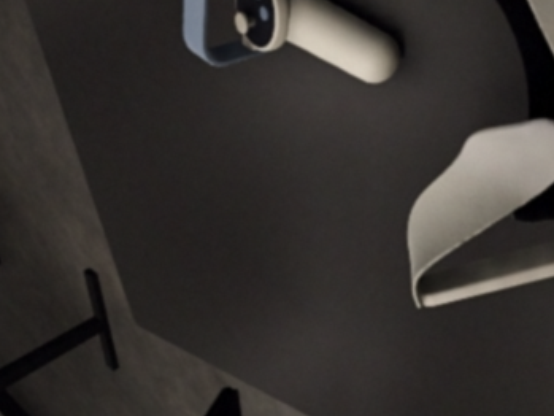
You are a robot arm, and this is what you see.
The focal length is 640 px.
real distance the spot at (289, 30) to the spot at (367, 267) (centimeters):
20.5
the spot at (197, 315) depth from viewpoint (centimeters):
79.8
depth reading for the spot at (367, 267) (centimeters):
52.3
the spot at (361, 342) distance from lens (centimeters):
57.3
